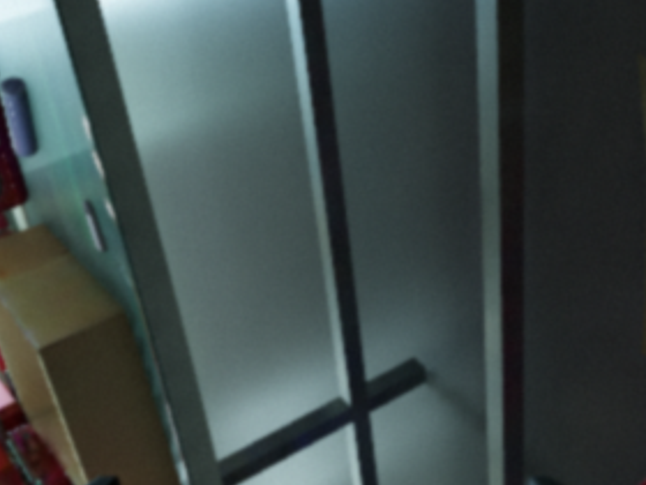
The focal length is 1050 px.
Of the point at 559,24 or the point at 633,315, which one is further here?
the point at 633,315

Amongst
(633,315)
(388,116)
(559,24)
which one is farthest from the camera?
(388,116)

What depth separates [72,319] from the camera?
29.73 inches

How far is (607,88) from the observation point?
4.397 ft

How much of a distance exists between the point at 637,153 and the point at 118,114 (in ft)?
2.855

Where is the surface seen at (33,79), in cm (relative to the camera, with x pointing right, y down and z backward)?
(-19.8, -11.1, -71.9)

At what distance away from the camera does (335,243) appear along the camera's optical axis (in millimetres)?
1838

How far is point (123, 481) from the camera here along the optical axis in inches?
31.41

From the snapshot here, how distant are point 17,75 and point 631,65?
2.635 feet

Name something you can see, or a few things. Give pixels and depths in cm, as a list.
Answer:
- cardboard box [56, 336]: 73.9 cm

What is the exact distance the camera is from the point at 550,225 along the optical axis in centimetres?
156.3

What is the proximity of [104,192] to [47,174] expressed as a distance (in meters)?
0.157

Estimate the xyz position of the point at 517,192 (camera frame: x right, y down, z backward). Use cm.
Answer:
(24.6, -6.2, -133.3)

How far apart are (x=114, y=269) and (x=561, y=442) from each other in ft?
4.012

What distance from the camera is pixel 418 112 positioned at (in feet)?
5.764

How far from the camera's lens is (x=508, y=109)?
4.123 feet

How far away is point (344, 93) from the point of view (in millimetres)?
1956
